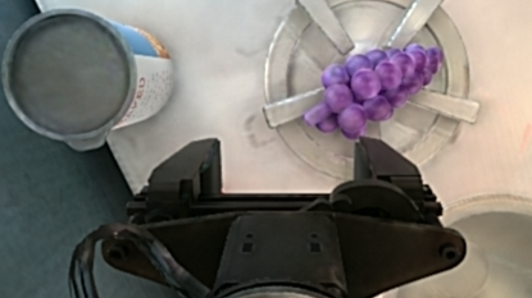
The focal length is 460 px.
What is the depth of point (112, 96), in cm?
22.2
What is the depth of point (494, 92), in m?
0.302
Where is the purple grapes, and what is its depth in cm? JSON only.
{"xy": [369, 99], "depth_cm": 26.1}
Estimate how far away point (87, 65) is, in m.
0.220
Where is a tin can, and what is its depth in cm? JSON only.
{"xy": [116, 74], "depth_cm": 22.1}
